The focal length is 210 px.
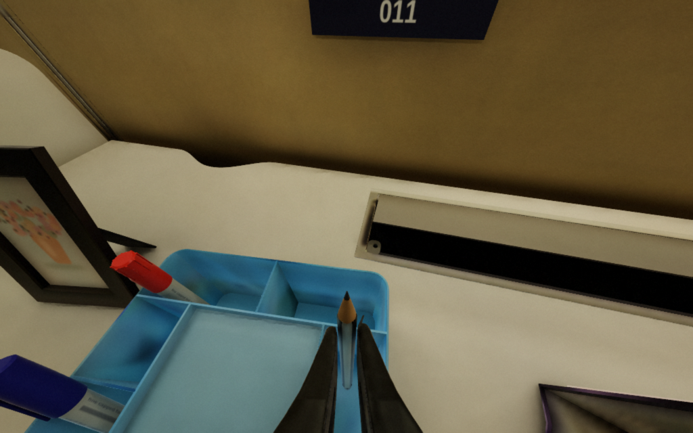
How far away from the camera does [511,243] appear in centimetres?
25.8

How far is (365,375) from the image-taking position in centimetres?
6.2

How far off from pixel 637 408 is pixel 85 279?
1.660 ft

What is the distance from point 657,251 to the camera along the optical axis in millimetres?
269

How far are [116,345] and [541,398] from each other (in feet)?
1.172

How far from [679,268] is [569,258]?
19.3 centimetres

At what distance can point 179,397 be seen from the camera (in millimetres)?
129

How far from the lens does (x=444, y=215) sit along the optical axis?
1.044 ft

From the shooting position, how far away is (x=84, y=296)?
24.7cm

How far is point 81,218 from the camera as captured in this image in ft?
0.634

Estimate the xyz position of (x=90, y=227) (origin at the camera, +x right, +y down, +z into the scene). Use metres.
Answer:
(-0.245, 0.011, 0.200)

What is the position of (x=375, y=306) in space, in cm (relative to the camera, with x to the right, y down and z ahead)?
(3.0, 9.2, 21.5)

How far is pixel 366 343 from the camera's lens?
7.6 centimetres

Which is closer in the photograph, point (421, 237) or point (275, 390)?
point (275, 390)

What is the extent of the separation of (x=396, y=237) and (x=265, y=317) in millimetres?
344

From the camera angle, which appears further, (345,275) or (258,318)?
(345,275)

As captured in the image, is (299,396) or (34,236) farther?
(34,236)
